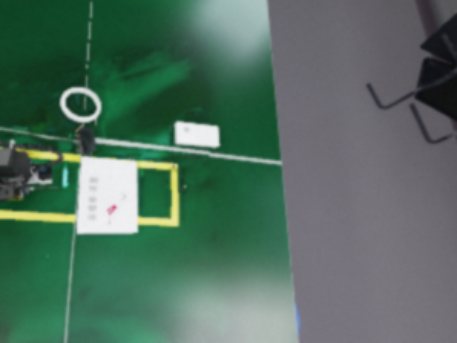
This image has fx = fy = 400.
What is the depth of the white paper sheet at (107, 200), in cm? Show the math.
Real size ≈ 20.3 cm
Endpoints: (107, 159), (107, 232)
Size in pixels = 232 - 159 = 73 px
Distance = focal length * real size / size in pixels = 400 * 20.3 / 73 = 111.2 cm
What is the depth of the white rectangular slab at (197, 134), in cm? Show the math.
Real size ≈ 14.2 cm
Endpoints: (175, 132), (219, 136)
Size in pixels = sqrt((219 - 175)^2 + (136 - 132)^2) = 44 px
Distance = focal length * real size / size in pixels = 400 * 14.2 / 44 = 129.1 cm
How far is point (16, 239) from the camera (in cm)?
94.3
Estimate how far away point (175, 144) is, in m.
1.21
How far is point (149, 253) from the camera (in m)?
1.07
